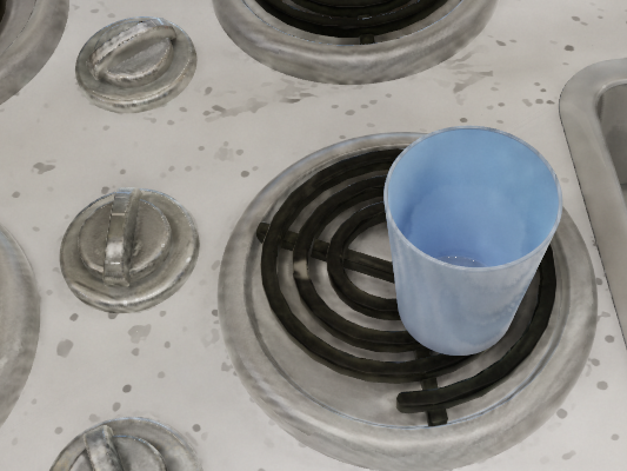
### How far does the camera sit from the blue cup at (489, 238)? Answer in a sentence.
Seen from the camera, the blue cup at (489, 238) lies at a depth of 29 cm.

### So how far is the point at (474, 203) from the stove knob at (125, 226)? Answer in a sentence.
The point at (474, 203) and the stove knob at (125, 226) are 13 cm apart.

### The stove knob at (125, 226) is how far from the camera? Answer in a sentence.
Seen from the camera, the stove knob at (125, 226) lies at a depth of 32 cm.

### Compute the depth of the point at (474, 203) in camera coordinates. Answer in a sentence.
The range from the camera to the point at (474, 203) is 28 cm.

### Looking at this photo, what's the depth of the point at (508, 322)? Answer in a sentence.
The distance from the camera to the point at (508, 322) comes out to 28 cm.

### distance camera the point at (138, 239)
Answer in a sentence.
The distance from the camera to the point at (138, 239) comes out to 33 cm.

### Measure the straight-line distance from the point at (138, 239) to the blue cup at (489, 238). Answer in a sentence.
The segment joining the point at (138, 239) and the blue cup at (489, 238) has a length of 13 cm.

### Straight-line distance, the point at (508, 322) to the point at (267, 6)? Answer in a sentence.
Taking depth into account, the point at (508, 322) and the point at (267, 6) are 18 cm apart.

